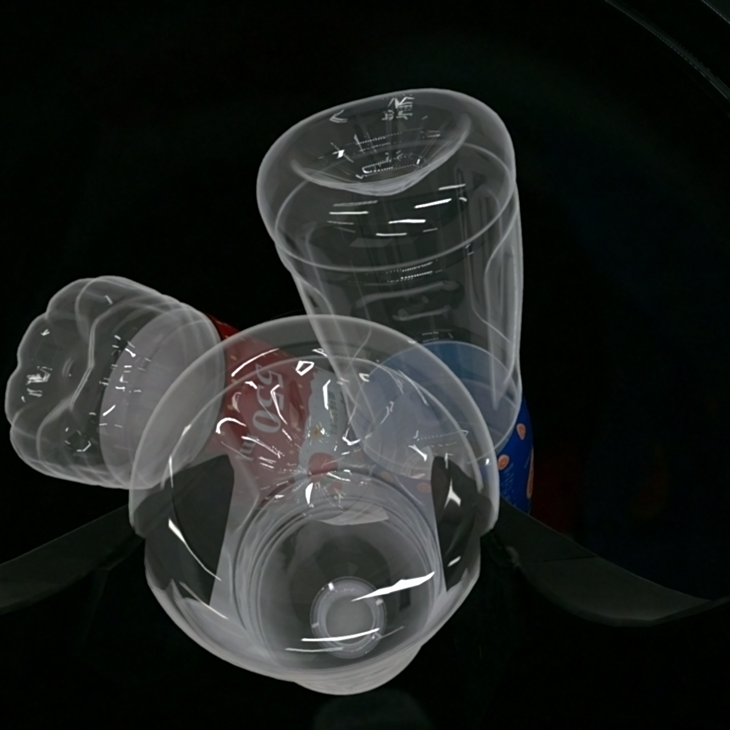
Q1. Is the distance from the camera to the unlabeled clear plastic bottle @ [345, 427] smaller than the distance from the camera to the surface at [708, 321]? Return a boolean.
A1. True

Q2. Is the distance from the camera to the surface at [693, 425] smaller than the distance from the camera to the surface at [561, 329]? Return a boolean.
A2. True

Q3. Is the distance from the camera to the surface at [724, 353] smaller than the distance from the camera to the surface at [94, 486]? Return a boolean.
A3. True

